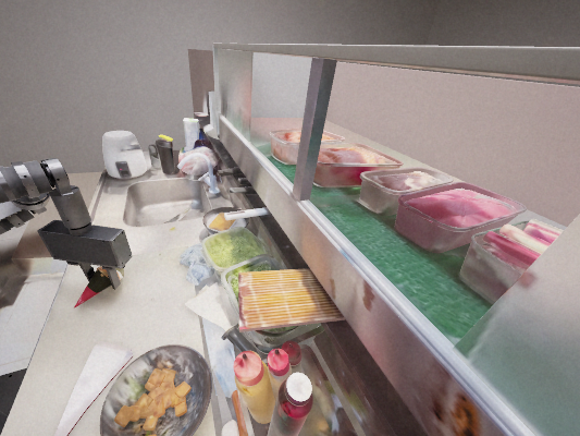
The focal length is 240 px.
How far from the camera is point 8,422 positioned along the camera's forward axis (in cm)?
37.6

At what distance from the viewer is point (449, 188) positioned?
0.502 meters

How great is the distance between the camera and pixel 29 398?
0.406m

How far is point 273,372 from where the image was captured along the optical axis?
1.223 ft

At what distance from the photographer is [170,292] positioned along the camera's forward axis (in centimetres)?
63.6

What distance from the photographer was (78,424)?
0.391 metres

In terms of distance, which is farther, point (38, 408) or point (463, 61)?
point (38, 408)

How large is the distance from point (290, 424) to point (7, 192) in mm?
555

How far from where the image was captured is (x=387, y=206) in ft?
1.516

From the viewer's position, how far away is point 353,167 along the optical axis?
541mm

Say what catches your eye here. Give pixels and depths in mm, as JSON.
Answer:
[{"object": "dark mixing bowl", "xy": [126, 386], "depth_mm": 413}, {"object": "food", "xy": [331, 158], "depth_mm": 537}]

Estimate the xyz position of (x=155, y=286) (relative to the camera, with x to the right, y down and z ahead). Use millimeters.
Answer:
(-383, 192, 646)

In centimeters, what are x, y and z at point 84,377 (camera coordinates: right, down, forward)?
(-40.9, 31.6, 44.3)

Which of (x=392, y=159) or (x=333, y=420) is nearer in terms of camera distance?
(x=333, y=420)

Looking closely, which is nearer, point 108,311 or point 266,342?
point 266,342

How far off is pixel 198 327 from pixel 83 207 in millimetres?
368

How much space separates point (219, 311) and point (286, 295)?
283 millimetres

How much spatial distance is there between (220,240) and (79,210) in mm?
408
